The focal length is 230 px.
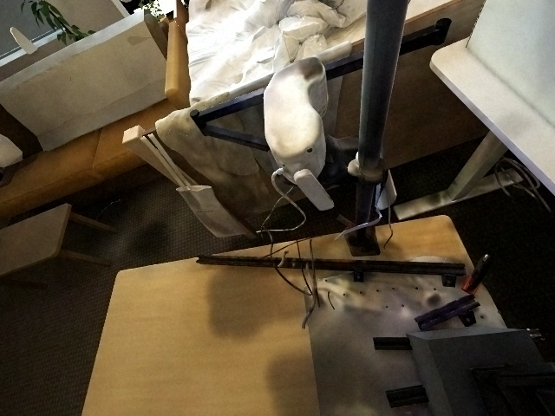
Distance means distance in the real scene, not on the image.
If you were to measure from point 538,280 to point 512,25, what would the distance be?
1188mm

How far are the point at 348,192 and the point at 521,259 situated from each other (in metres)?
0.923

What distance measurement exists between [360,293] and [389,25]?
550 mm

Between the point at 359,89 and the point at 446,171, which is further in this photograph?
the point at 446,171

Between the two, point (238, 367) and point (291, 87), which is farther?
point (238, 367)

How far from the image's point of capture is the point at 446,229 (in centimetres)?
58.5

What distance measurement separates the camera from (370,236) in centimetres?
62.9

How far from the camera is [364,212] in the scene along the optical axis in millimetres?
469

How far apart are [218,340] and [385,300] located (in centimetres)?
46.1

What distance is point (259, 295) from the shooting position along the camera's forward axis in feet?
2.144

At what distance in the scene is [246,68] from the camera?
124.7cm

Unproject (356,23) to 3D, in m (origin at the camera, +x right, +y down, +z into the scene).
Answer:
(0.438, -1.004, 1.216)

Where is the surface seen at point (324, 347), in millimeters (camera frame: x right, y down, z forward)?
(116, 338, 541)

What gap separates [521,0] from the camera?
42.2 cm

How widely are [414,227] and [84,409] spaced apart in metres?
1.057

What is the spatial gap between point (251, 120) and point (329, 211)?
2.993 ft

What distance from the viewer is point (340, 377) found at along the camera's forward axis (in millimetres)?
508

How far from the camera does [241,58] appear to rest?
1.278m

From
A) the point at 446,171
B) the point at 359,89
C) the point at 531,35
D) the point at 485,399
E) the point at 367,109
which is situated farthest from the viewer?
the point at 446,171

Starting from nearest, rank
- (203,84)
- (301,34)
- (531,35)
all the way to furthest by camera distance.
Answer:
(531,35) → (301,34) → (203,84)

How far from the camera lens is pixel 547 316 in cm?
96.2

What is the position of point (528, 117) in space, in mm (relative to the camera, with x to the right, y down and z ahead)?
(528, -190, 453)
